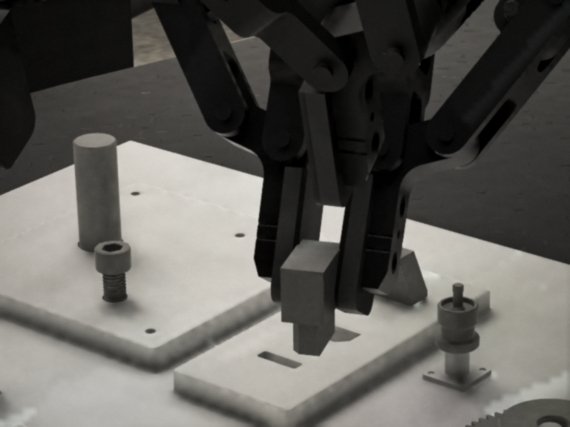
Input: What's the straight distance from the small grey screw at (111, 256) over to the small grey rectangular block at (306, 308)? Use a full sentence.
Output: As the crow flies, the small grey screw at (111, 256) to the small grey rectangular block at (306, 308) is 192 mm.
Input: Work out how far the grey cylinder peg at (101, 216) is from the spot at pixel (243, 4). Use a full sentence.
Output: The distance of the grey cylinder peg at (101, 216) from the spot at pixel (243, 4) is about 329 mm.
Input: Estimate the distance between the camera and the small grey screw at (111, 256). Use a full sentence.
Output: The distance from the camera to the small grey screw at (111, 256) is 773 mm.
